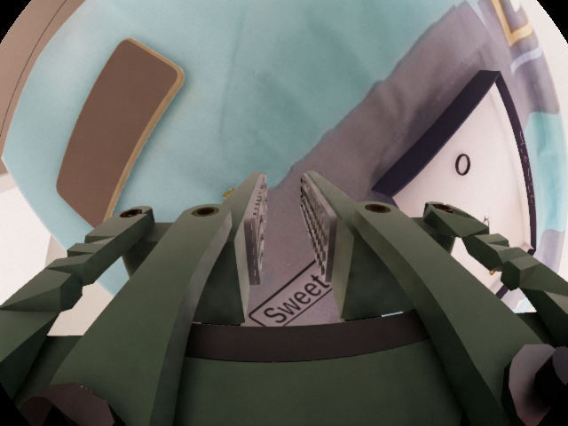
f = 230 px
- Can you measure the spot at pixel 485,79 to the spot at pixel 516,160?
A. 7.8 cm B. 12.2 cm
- B. 12.2 cm
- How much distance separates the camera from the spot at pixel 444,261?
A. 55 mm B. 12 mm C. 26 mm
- C. 26 mm
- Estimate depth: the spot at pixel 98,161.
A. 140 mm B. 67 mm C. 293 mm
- A. 140 mm
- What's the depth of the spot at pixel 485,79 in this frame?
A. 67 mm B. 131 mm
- B. 131 mm
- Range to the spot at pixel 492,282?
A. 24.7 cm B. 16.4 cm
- A. 24.7 cm
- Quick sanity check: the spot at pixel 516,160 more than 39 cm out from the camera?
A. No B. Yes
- A. No
